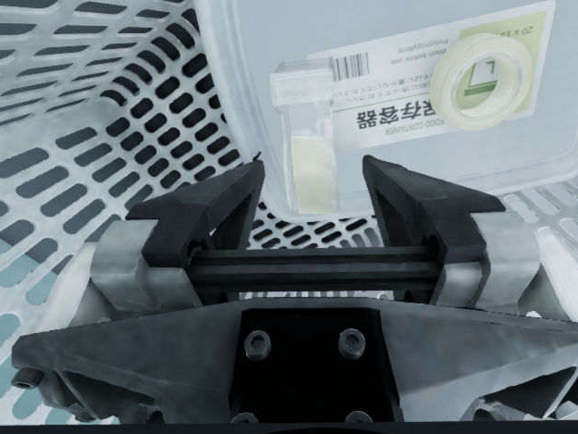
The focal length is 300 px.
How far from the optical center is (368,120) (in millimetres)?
155

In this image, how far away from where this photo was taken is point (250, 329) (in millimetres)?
62

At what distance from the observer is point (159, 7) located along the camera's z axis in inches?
6.52

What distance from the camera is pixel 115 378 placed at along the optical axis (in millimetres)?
68

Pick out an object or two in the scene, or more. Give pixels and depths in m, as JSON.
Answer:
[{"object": "grey shopping basket", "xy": [16, 137], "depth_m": 0.186}]

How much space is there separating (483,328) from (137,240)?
92 mm

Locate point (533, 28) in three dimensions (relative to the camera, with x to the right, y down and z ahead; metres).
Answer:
(0.114, -0.088, 0.125)

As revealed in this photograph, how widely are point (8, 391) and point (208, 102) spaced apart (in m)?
0.20

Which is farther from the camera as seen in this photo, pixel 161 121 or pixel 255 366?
pixel 161 121

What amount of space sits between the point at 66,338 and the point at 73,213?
0.15 meters

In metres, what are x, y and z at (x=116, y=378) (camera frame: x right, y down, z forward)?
(-0.036, 0.034, 0.068)

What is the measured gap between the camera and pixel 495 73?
13.7 centimetres

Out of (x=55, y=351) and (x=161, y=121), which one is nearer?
(x=55, y=351)

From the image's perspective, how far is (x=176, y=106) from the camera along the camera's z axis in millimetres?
247

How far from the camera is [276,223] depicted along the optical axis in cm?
30.6

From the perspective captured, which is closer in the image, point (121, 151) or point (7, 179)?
point (7, 179)

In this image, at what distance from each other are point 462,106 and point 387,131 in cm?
4.1

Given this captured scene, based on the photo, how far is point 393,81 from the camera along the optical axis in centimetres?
14.2
